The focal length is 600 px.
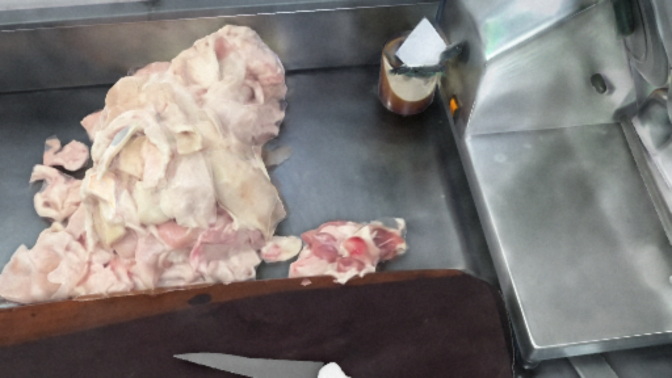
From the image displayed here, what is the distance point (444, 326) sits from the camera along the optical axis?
0.62 meters

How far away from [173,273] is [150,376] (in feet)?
0.36

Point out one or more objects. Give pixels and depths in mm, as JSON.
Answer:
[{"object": "fat scrap", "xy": [244, 179], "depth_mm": 656}]

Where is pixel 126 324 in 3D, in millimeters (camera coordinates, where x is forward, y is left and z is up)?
(614, 213, -138)

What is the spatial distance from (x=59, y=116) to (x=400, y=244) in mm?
490

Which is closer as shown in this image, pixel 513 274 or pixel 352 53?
pixel 513 274

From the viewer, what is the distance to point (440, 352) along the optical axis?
604 mm

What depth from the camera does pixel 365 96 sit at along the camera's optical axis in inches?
33.35

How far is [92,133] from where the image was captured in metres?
0.79

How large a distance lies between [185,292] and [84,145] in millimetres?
271

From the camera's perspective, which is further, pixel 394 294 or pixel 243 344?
pixel 394 294

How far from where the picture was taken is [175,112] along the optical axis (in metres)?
0.66

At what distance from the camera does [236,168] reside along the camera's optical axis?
656 millimetres

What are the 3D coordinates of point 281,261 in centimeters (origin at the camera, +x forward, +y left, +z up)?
(69.7, 6.3, -8.4)

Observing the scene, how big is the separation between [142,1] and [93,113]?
6.34 inches

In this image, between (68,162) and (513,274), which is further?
(68,162)

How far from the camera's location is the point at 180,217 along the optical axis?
2.035 feet

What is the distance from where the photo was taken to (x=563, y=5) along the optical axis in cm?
62.7
